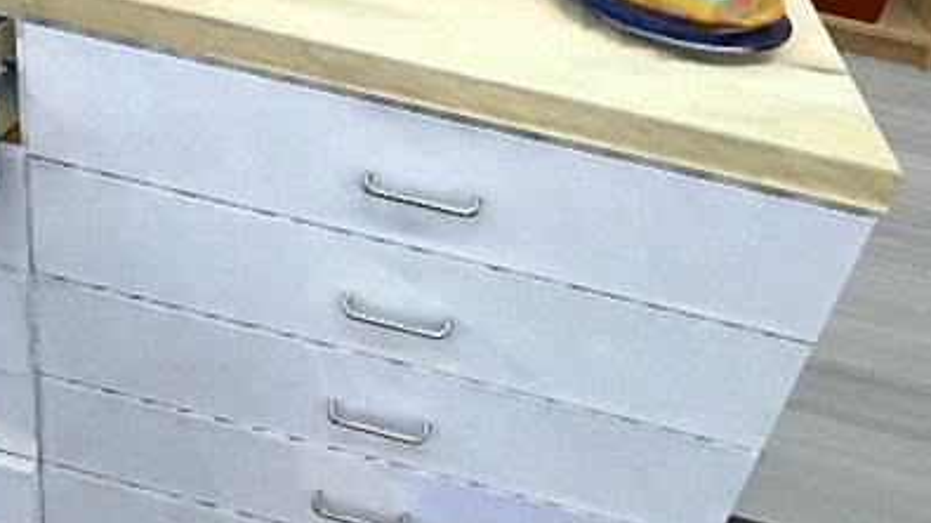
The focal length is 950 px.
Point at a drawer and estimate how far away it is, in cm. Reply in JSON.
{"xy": [677, 394], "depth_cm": 92.0}
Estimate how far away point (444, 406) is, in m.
0.98
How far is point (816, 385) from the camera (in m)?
1.88
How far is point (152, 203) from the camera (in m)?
0.92
